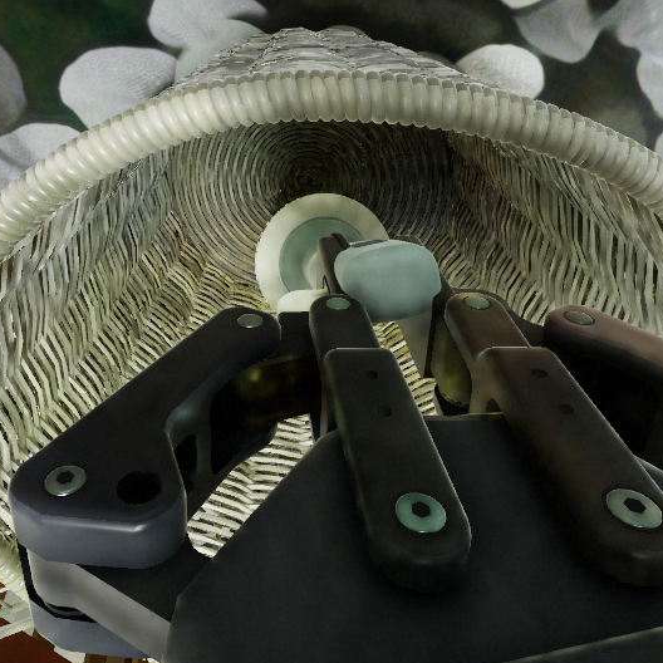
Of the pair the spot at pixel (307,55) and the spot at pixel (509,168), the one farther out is the spot at pixel (509,168).
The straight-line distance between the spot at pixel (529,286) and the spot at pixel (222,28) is 24 cm.
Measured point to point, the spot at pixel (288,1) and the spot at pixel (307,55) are 20 cm apart.
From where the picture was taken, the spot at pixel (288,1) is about 36 cm away.
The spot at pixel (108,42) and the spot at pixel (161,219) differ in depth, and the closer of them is the spot at pixel (108,42).
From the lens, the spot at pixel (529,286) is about 35 cm away.
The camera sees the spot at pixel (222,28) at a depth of 37 cm.
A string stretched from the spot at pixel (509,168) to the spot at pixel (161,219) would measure 22 cm.
